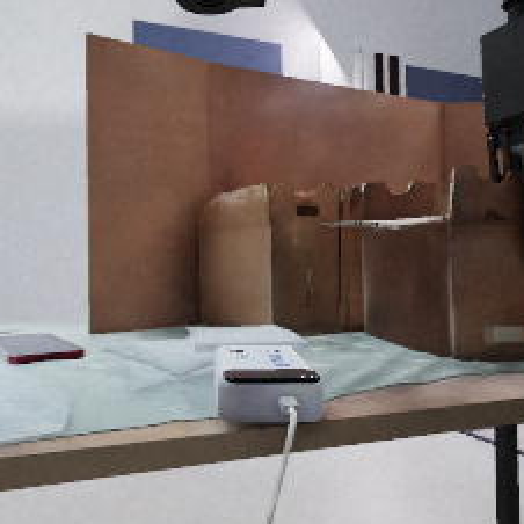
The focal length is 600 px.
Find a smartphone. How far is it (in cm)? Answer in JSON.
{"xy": [24, 351], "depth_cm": 62.6}
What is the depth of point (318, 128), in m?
1.09
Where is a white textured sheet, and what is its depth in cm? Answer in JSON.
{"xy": [253, 335], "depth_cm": 56.0}
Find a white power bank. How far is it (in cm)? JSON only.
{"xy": [239, 390], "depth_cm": 37.4}
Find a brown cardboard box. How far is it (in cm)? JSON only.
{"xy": [437, 265], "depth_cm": 59.7}
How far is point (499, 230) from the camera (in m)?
0.58
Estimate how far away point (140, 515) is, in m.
1.45
